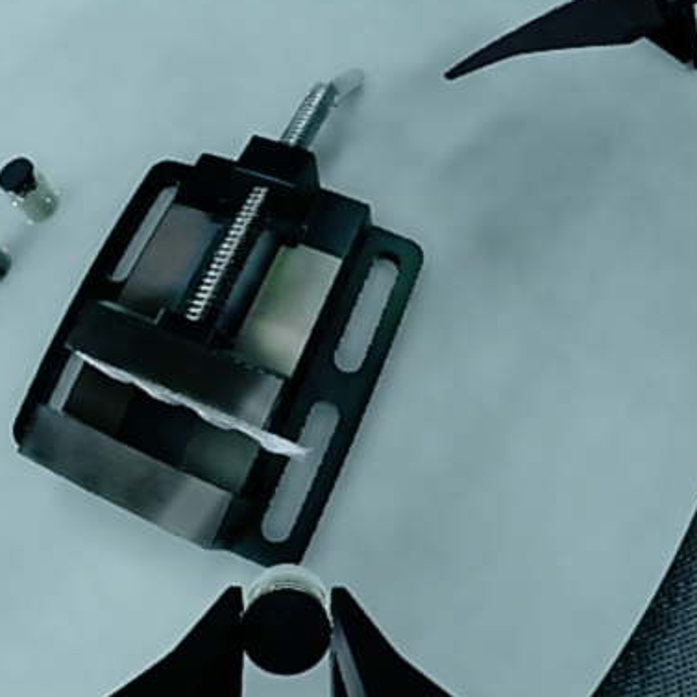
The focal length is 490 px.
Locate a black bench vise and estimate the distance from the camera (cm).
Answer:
(156, 463), 14.2 cm

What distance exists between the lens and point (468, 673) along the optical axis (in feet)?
0.565

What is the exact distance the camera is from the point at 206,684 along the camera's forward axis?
55 millimetres

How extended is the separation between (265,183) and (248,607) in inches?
5.84

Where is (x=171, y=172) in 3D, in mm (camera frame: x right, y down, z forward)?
(-81, -87, 216)

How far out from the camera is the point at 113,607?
164 millimetres

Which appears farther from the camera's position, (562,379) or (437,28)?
(437,28)

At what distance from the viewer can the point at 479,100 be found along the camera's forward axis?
0.263m

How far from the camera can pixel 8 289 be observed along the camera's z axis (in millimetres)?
200

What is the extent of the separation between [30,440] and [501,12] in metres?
0.396

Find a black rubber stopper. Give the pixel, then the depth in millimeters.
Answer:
[274, 646], 84 millimeters

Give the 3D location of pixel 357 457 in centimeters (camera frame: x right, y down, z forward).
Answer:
(0.4, 4.4, 19.4)

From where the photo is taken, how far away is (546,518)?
196 millimetres

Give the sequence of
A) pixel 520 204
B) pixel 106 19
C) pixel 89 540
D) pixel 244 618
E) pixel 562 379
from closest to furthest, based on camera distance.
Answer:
pixel 244 618 → pixel 89 540 → pixel 562 379 → pixel 520 204 → pixel 106 19

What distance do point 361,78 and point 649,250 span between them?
184mm

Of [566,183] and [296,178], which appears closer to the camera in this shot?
[296,178]

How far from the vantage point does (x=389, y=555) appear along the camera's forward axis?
184 millimetres

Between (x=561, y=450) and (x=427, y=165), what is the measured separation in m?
0.152

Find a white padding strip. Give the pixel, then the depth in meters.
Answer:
(217, 416), 0.146 meters

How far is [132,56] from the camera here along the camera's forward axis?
9.93 inches
